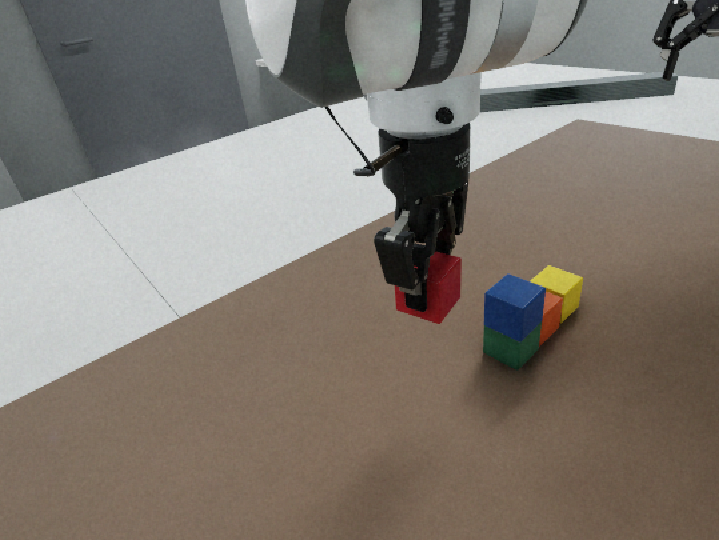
<question>What's the depth to the red block at (450, 276)?</question>
<answer>18.2 inches.</answer>
<question>Is the gap between the camera and the green block at (512, 350) smaller than 40 inches? True or false?</question>
<answer>True.</answer>
<question>Estimate the true distance between pixel (392, 260) and the yellow block at (558, 284).</question>
<answer>13.0 inches.</answer>
